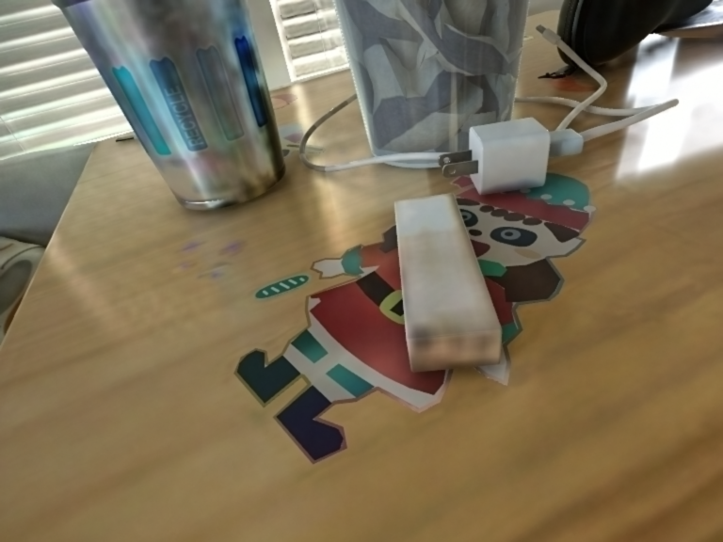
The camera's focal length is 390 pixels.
(1) Depth check: which is nearer the camera, the white cable at pixel column 639, row 116 or the rectangular wooden block at pixel column 447, row 306?
Solution: Should be the rectangular wooden block.
(2) How far away does pixel column 291, row 133 sit from the point where this was shot?
Solution: Around 311 millimetres.
(3) what depth is pixel column 654, row 288 at
Solution: I'd say 120 millimetres.
(4) What's the distance to the white charger at pixel column 515, row 167 from the camera position?
Solution: The camera is 170 millimetres from the white charger at pixel column 515, row 167.
(5) Looking at this photo, what's the depth of pixel column 714, row 311?
Solution: I'd say 110 millimetres.
(6) Range to pixel column 488, row 261?
Solution: 144 millimetres.
(7) How far off is the white cable at pixel column 639, row 116 from the white charger at pixel column 515, row 167?
Solution: Around 61 millimetres.
(8) Distance of the rectangular wooden block at pixel column 447, row 306 relative to pixel column 488, row 261?
Solution: I'd say 44 millimetres.
